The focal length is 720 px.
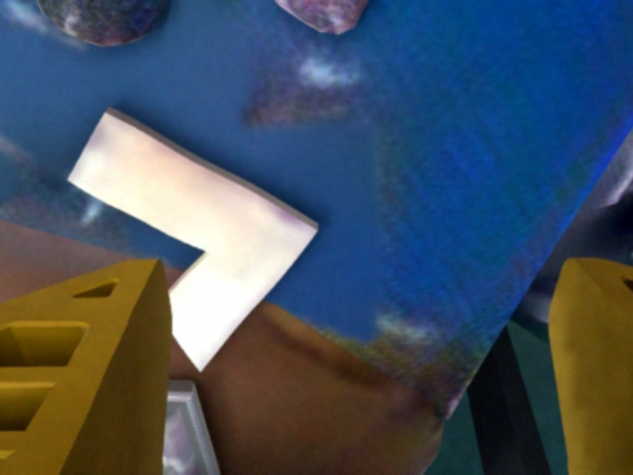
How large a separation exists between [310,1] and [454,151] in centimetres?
6.6

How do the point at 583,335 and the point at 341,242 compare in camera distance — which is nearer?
the point at 583,335

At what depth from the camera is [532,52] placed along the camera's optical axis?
0.20 m

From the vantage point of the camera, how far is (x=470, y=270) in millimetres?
246

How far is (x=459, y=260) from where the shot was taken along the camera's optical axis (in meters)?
0.24

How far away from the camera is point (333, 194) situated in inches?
9.13

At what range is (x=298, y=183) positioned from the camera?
0.23 meters

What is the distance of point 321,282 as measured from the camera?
25.1 cm

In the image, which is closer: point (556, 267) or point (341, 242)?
point (341, 242)

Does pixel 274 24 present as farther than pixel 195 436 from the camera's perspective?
No

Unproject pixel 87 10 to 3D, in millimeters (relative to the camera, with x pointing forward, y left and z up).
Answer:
(191, 61, 61)

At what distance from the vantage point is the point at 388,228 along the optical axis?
0.24m

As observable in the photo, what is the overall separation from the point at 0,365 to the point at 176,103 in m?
0.15

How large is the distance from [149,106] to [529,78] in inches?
4.45

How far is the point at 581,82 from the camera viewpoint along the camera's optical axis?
0.688ft

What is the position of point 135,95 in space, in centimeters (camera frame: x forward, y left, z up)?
(21.6, 5.4, 4.3)

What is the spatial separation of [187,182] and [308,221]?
0.133 ft
